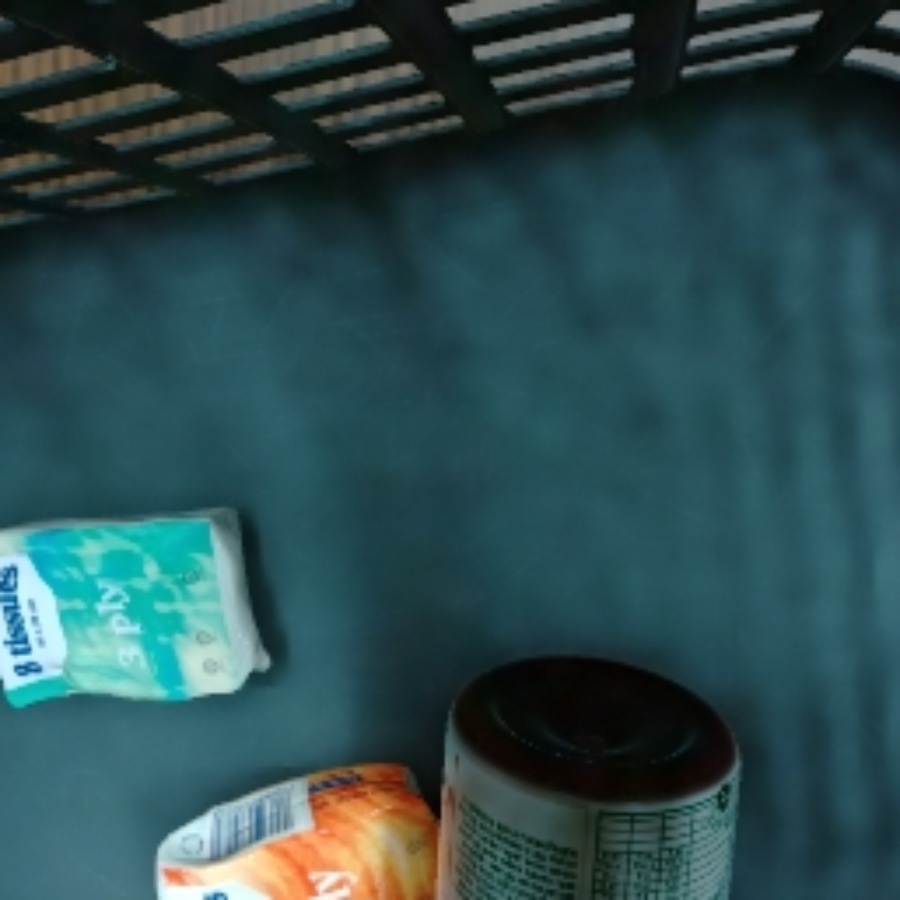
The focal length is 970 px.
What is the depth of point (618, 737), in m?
0.226
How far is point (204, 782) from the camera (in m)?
0.295
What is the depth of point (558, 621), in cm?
25.7
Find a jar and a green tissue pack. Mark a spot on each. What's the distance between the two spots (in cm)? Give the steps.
Jar: at (551, 828), depth ≈ 19.7 cm
Green tissue pack: at (159, 635), depth ≈ 25.8 cm
Difference across the image ≈ 9.7 cm
Depth difference = 25.8 − 19.7 = 6.1 cm
Total distance = √(difference across the image² + depth difference²) = √(9.7² + 6.1²) = 11.5 cm
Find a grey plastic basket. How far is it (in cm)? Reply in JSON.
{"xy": [642, 292], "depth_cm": 23.4}
